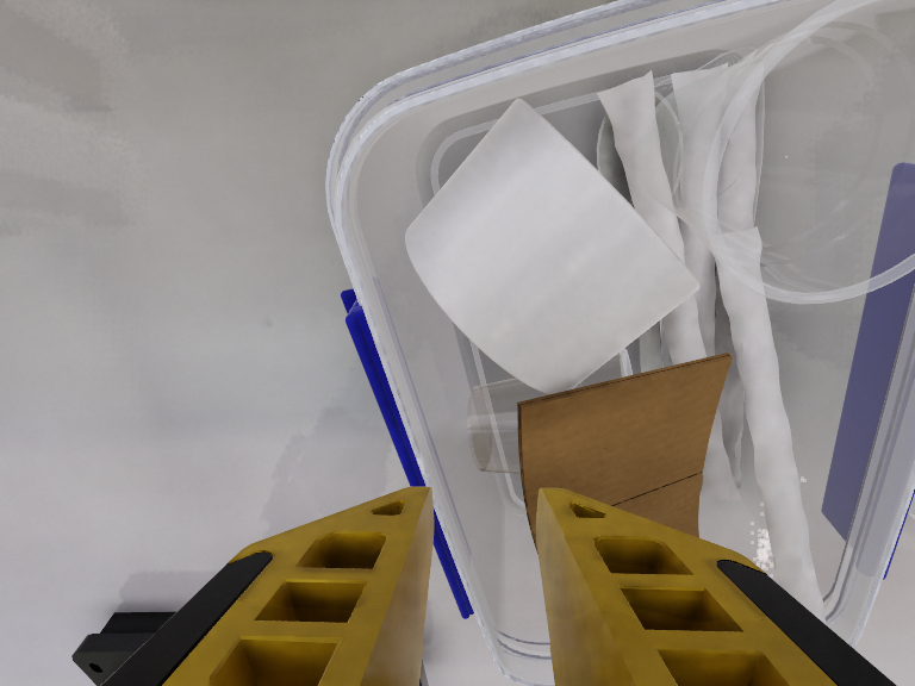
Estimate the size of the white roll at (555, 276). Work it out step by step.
Real size ≈ 5.7 cm
Opposite edges: (452, 173), (625, 346)
Size in pixels = √((625 − 452)² + (346 − 173)²) = 245 px
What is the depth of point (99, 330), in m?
0.179
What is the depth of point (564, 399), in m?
0.108
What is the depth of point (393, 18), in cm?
12.6
